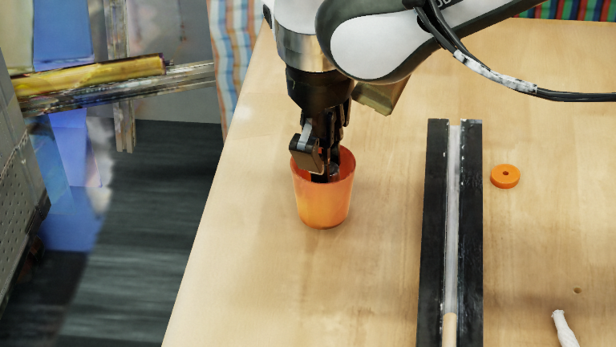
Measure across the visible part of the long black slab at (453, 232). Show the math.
True size ≈ 6.7 cm
Endpoints: (422, 232), (482, 232)
Size in the image = 482 - 422 = 60 px
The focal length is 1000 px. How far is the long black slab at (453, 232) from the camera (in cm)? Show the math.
Depth = focal length * true size / size in the image = 1000 * 6.7 / 60 = 111.7 cm
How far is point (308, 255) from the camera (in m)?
1.18
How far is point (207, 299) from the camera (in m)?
1.13
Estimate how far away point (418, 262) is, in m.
1.16
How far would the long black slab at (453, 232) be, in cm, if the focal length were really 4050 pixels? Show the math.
Depth = focal length * true size / size in the image = 4050 * 6.7 / 60 = 452.2 cm
